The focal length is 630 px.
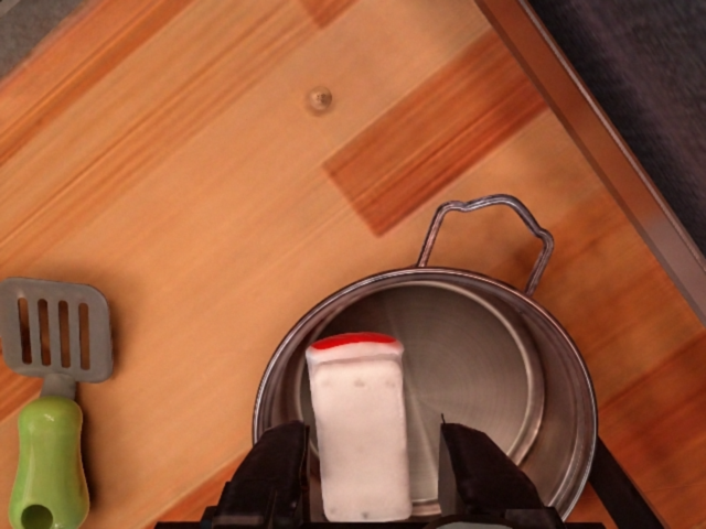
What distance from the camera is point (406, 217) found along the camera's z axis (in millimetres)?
200

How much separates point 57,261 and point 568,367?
0.161 metres

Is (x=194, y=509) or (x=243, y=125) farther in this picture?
(x=194, y=509)

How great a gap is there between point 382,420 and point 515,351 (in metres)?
0.055

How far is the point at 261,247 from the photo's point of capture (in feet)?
0.663

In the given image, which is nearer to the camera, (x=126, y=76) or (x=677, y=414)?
(x=126, y=76)

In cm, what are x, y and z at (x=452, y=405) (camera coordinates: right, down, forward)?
(3.3, 4.7, 21.1)

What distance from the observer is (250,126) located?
0.195m

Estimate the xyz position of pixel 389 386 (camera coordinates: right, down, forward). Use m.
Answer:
(0.010, 0.034, 0.177)

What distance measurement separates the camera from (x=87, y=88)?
19.2 centimetres

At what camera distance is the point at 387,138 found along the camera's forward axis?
0.196 meters

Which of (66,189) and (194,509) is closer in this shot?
(66,189)

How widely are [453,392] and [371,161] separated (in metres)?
0.081

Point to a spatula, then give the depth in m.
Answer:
[45, 450], 0.197 m

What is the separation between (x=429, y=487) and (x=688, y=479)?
3.54 inches

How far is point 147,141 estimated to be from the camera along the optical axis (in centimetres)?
19.5

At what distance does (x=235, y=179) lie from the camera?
198mm

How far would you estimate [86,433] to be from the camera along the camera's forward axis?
21.4 centimetres
